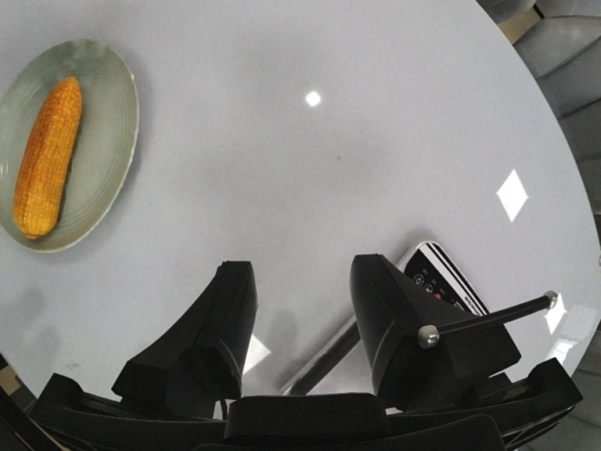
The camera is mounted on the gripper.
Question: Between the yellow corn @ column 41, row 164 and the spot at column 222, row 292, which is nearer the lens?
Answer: The spot at column 222, row 292

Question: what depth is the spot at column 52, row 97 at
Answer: 142 millimeters

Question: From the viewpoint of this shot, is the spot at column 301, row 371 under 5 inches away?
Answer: No

